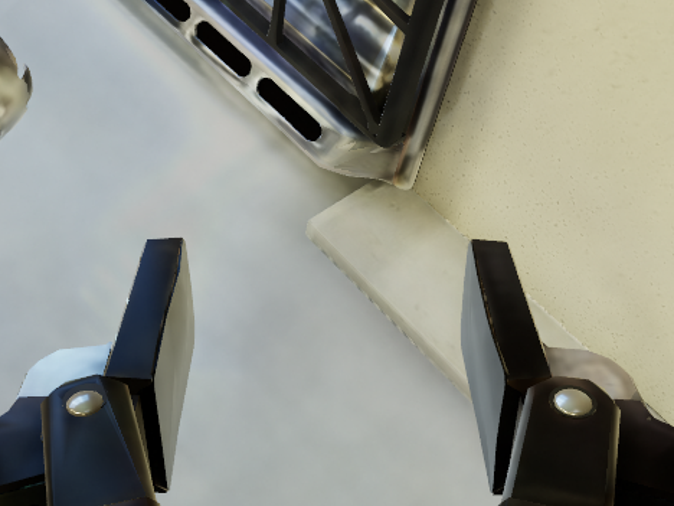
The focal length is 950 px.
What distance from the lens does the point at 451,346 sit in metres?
0.754

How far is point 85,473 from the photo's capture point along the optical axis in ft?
0.358

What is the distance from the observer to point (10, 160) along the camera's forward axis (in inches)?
32.00

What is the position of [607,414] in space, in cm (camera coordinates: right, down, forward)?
(3.3, 2.0, 11.9)

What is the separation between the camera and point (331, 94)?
0.784 m

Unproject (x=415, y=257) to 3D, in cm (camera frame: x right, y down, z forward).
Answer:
(6.6, 0.3, 80.0)

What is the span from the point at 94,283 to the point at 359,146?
0.245m

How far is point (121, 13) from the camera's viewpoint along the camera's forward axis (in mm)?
942

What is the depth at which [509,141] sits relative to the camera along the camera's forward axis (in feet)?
2.367

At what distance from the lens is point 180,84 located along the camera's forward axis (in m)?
0.898

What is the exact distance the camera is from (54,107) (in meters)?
0.856

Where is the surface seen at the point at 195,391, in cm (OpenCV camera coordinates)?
(-10.7, 10.3, 71.7)

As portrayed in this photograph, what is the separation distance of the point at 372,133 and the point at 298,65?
0.093m

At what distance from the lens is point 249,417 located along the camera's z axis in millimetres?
712
